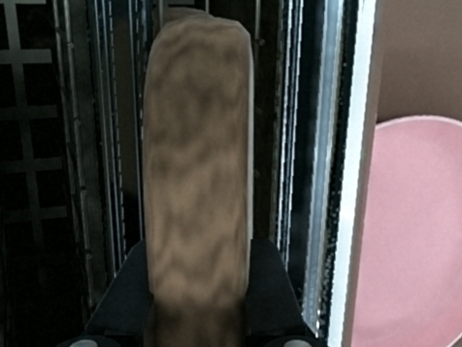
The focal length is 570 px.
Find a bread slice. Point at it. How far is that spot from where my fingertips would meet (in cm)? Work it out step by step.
Where the fingertips would meet: at (206, 283), depth ≈ 13.3 cm
Bread slice: at (202, 188), depth ≈ 9.7 cm
Ahead = object depth - fingertip depth = 9.7 - 13.3 = -3.6 cm
Right of the fingertips ≈ 0.1 cm
Down from the fingertips ≈ -2.1 cm
Straight-line distance = sqrt(ahead^2 + right^2 + down^2) = sqrt((-3.6)^2 + 0.1^2 + (-2.1)^2) = 4.2 cm
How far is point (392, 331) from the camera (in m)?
0.435
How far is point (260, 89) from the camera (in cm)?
15.2
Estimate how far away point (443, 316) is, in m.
0.436
